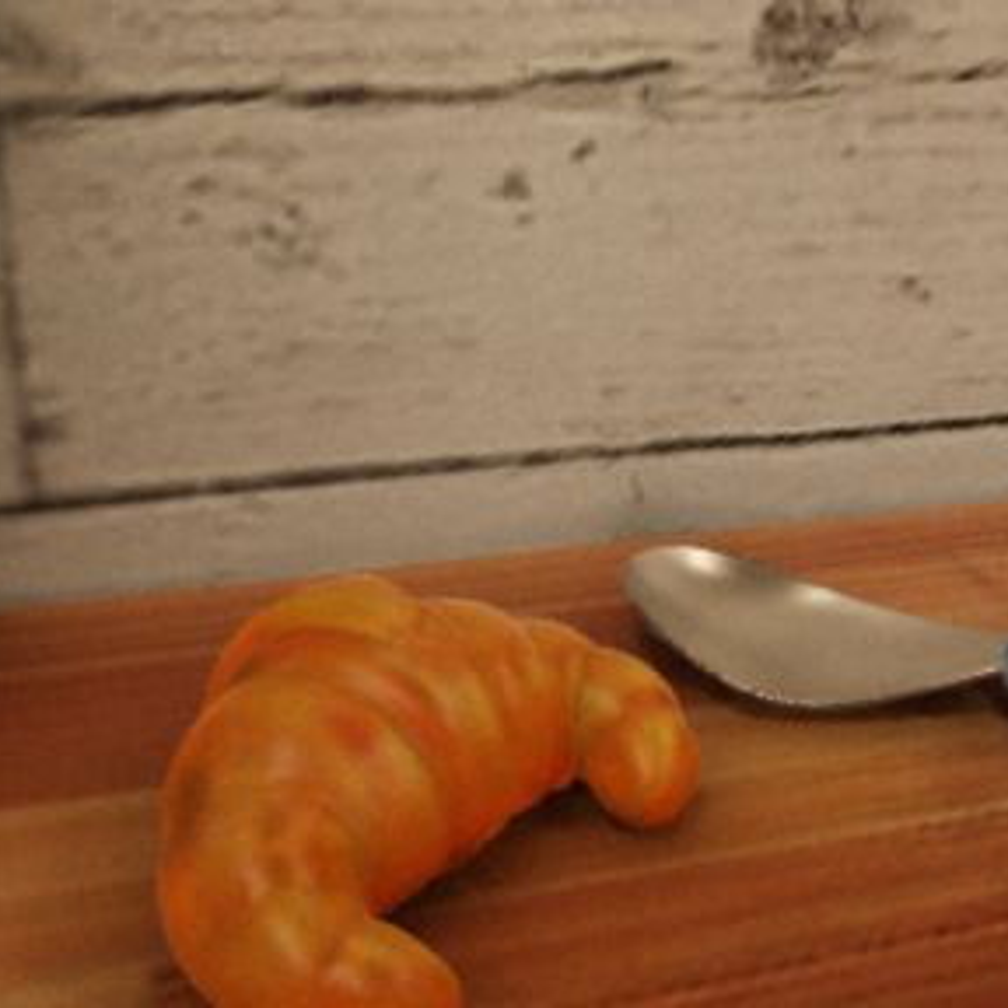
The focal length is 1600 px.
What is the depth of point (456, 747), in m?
0.150
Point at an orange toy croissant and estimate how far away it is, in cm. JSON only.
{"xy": [379, 782], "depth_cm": 14.5}
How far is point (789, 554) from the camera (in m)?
0.237
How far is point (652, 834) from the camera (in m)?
0.170
